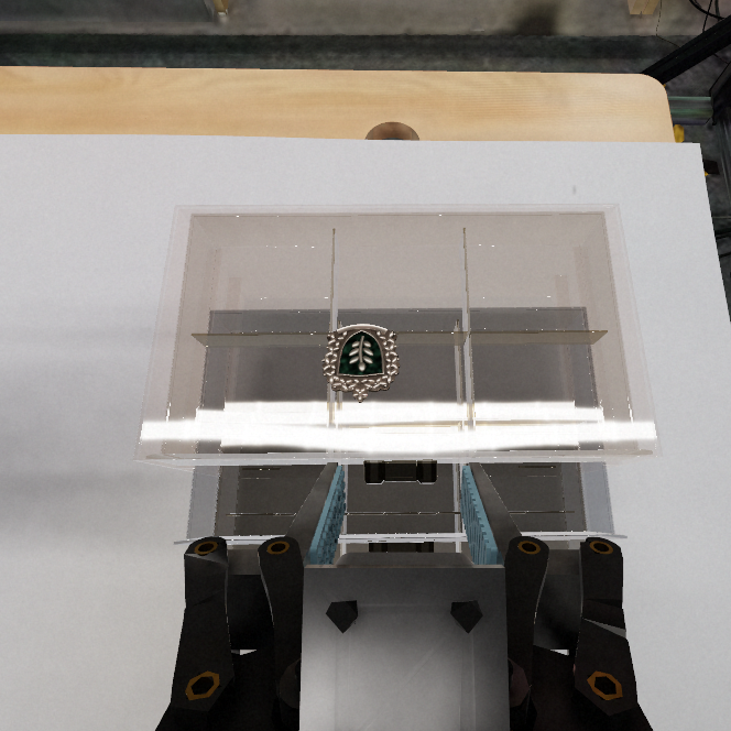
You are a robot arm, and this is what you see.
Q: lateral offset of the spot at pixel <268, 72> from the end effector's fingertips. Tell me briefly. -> Probably 4.9 inches to the left.
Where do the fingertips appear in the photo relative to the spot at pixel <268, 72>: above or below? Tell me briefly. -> In the photo, the fingertips are below the spot at pixel <268, 72>.
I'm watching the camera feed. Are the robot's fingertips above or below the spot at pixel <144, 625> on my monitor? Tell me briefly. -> The robot's fingertips appear above the spot at pixel <144, 625> in the photo.
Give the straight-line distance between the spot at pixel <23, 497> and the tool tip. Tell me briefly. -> Close to 10.5 inches.
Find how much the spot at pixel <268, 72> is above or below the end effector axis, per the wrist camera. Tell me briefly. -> Roughly 10.5 inches up.
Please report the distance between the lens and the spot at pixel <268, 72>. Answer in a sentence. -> It's about 15.7 inches away.
